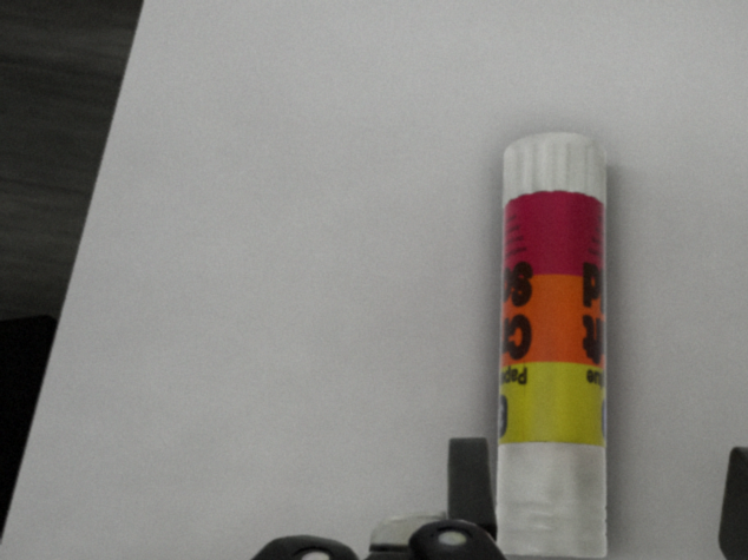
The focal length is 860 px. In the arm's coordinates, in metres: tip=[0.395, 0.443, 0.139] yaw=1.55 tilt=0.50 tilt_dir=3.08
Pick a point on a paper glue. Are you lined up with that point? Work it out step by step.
Paper glue: pixel (533, 356)
Going straight down, the gripper lands at: (557, 493)
Offset right in the picture ≈ -0.007 m
Offset up in the picture ≈ 0.035 m
Picture right, in the arm's axes = (cos(yaw), sin(yaw)) = (cos(1.55), sin(1.55)) = (0.021, 1.000)
Picture up, in the arm's axes = (-sin(yaw), cos(yaw)) = (-1.000, 0.021)
Move = offset right × picture right + offset up × picture up = -0.007 × (0.021, 1.000) + 0.035 × (-1.000, 0.021) = (-0.035, -0.006) m
Target = tip + move = (0.395, 0.443) + (-0.035, -0.006) = (0.360, 0.437) m
Length of the move = √((-0.035)² + (-0.006)²) = 0.036 m
Lined up (within 0.02 m)? 0.036 ≥ 0.02, so no
